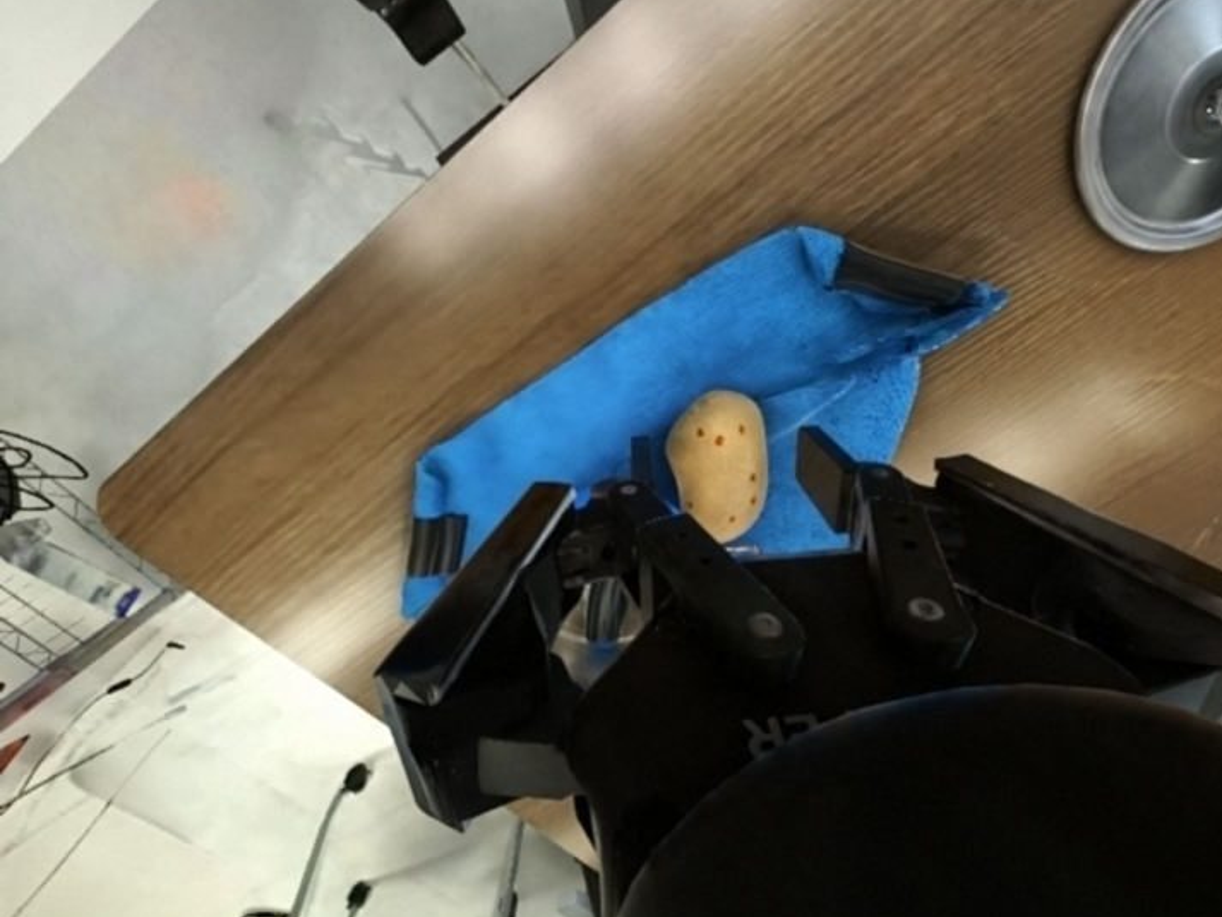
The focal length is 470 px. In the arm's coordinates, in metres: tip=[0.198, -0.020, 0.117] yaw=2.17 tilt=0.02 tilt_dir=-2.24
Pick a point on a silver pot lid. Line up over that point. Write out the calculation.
Silver pot lid: pixel (1197, 107)
Where the gripper would land: (713, 428)
Gap right in the image ≈ 0.177 m
Gap up in the image ≈ 0.108 m
Image right, in the arm's axes = (cos(yaw), sin(yaw)) = (cos(2.17), sin(2.17)) = (-0.564, 0.826)
Image up, in the arm's axes = (-sin(yaw), cos(yaw)) = (-0.826, -0.564)
Move = gap right × image right + gap up × image up = 0.177 × (-0.564, 0.826) + 0.108 × (-0.826, -0.564) = (-0.189, 0.085) m
Goal = tip + move = (0.198, -0.020) + (-0.189, 0.085) = (0.009, 0.065) m
Length of the move = √((-0.189)² + 0.085²) = 0.207 m
Already lined up (within 0.02 m)? 0.207 ≥ 0.02, so no
